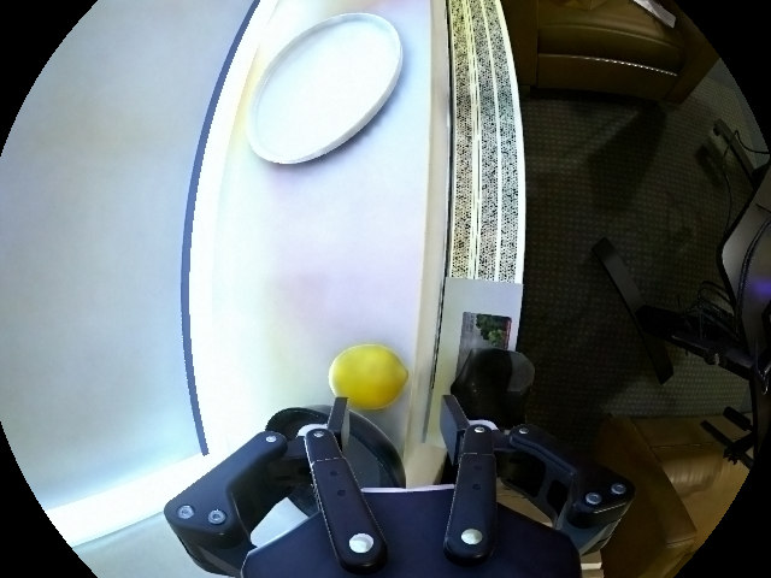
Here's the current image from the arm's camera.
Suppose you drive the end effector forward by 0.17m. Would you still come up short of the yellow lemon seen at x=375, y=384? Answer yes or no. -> no
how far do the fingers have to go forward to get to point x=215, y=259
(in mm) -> 275mm
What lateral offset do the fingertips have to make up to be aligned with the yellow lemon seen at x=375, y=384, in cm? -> left by 1.4cm
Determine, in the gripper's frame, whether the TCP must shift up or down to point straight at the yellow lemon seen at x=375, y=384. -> down
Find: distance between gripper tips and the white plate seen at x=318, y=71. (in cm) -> 42.3cm
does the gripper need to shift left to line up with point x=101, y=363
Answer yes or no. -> yes
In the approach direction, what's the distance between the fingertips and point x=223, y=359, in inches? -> 10.6in
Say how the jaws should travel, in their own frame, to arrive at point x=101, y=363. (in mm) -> left by 419mm, down by 47mm, forward by 100mm
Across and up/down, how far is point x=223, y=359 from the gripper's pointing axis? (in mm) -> left by 285mm, down by 71mm
